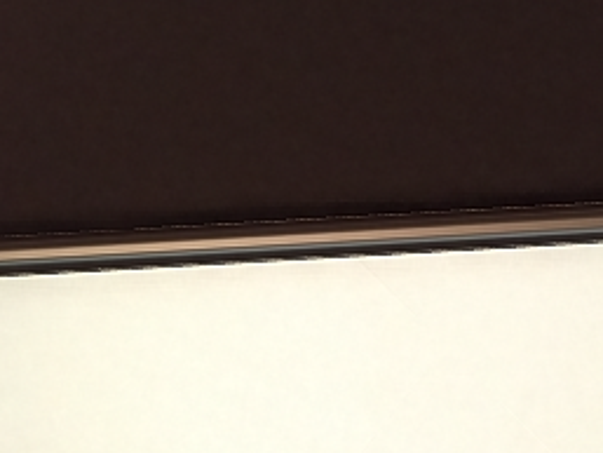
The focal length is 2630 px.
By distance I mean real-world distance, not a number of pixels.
How far is it from the spot at 31,22 over to the spot at 531,36? Answer in a sentence. As the crow flies, the spot at 31,22 to the spot at 531,36 is 15.3 cm.
Are the camera and the spot at 536,407 more than 60 cm apart? Yes.
Let me know the depth of the spot at 421,52. Answer in a sentence. From the viewpoint of this photo, the spot at 421,52 is 80.4 cm away.
I'd like the distance from the camera to the spot at 69,423. Answer in a sentence. The picture puts the spot at 69,423 at a depth of 80.3 cm.
How far off is the spot at 531,36 from whoever took this picture? Answer in a sentence. The camera sees the spot at 531,36 at a depth of 80.3 cm.
Give me the depth of the spot at 31,22. Answer in a sentence. Measured from the camera, the spot at 31,22 is 81.4 cm away.
